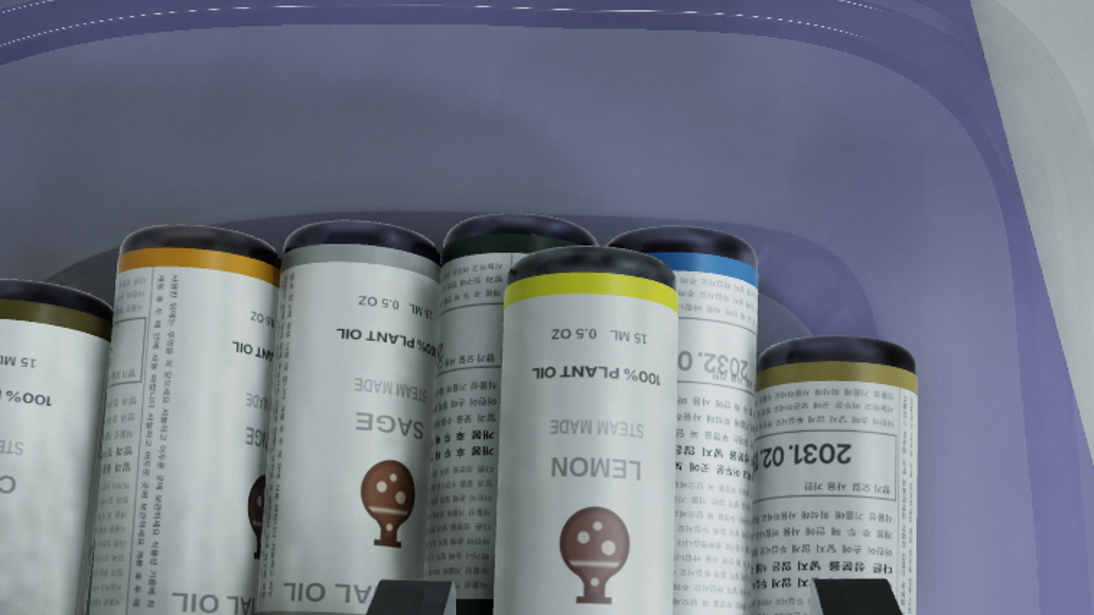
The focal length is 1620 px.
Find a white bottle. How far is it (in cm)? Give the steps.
Position in the image: (621, 365)
Edge pixels: (498, 494), (675, 498)
Apparent span = sqrt((675 - 498)**2 + (498 - 494)**2) = 177 px
Real span ~ 2.3 cm
Distance = focal length * real span / apparent span = 1620 * 2.3 / 177 = 21.1 cm
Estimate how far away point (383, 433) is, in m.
0.23
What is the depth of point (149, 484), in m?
0.23
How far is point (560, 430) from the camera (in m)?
0.21
